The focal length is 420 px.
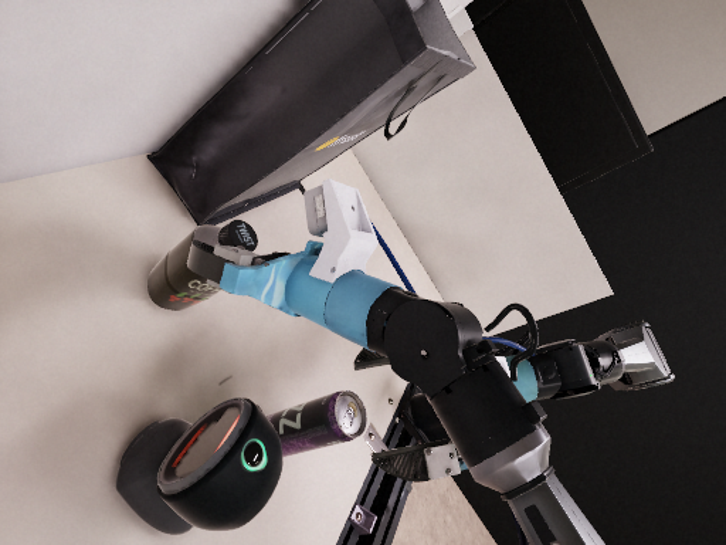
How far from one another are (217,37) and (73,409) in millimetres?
399

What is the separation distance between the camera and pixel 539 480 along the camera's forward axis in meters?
0.25

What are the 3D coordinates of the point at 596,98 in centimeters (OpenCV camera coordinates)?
(63.0, -46.9, 113.4)

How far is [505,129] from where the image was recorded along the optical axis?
96.9 centimetres

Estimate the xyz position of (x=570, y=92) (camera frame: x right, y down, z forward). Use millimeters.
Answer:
(569, -491, 1150)

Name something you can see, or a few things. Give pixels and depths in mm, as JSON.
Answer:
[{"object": "black barcode scanner", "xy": [231, 446], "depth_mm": 364}, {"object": "dark grey bag", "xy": [216, 176], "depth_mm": 593}, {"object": "purple can", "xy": [289, 423], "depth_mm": 504}]

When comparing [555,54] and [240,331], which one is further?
[555,54]

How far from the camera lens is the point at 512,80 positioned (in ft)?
3.90

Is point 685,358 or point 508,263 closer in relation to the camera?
point 508,263

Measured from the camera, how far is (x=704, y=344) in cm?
156.6

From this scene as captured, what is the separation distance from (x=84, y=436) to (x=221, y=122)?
387 mm

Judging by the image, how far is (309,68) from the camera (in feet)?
1.58

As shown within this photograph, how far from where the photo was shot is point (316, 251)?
395mm

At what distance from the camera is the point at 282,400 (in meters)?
0.61

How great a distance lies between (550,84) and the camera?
3.803 feet

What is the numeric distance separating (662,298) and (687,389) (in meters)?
0.41

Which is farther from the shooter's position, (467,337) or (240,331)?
(240,331)

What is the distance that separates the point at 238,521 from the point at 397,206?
0.89m
